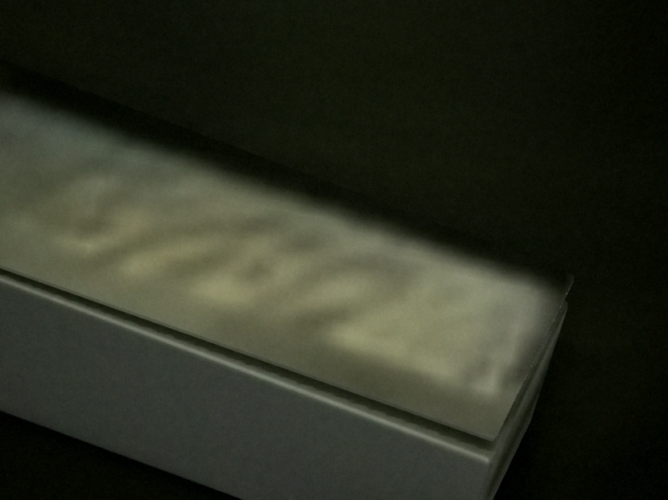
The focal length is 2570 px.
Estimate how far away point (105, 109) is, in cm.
48.4
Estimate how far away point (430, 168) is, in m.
0.537
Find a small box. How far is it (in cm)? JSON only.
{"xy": [381, 385], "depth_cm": 44.5}
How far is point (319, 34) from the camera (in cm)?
56.1
